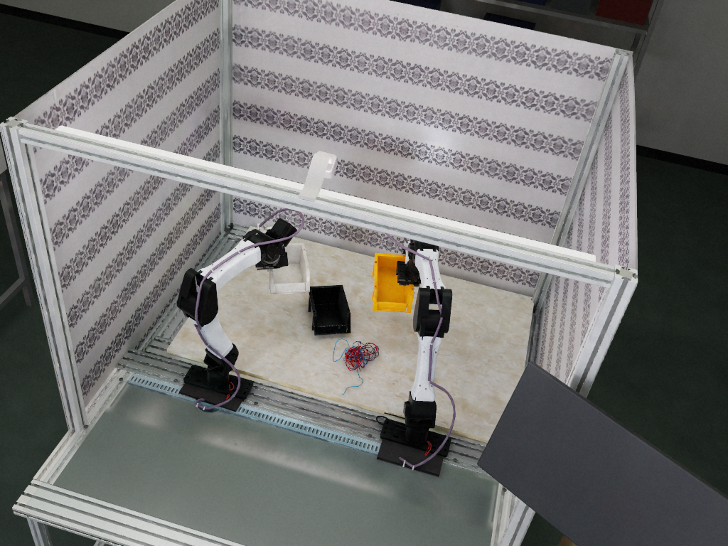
5.4ft: is the black bin at (325,303) farther than that from the camera?
yes
Find the distance between the orange bin at (382,297) and the camera. Answer in a sentence.
Looking through the camera, the orange bin at (382,297) is about 7.8ft away.
Report the point-to-point distance between the orange bin at (382,297) and the black bin at (325,303). Answer in a sentence.
The vector from the orange bin at (382,297) to the black bin at (325,303) has a length of 0.9ft.
Give the 3D distance separating pixel (206,119) and pixel (609,132). Answer in a sentence.
The vector from pixel (206,119) to pixel (609,132) has a length of 4.2ft.
quick q: pixel (231,8) under 15ft from the cam?
yes
Estimate the extra distance from the camera to pixel (609,132) compared with pixel (116,72). Answer in a sentence.
Subtracting the depth of pixel (116,72) from that of pixel (609,132) gives 1.0ft.
What depth does the camera see pixel (88,84) at? Answer in a sentence.
Measured from the camera, pixel (88,84) is 5.7ft away.
